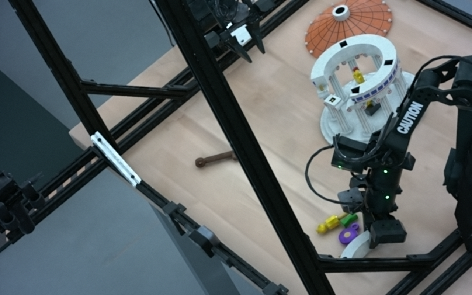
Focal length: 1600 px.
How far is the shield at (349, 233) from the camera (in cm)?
320.0
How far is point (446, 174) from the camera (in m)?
2.892
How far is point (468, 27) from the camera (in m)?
3.429
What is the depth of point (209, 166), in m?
3.435
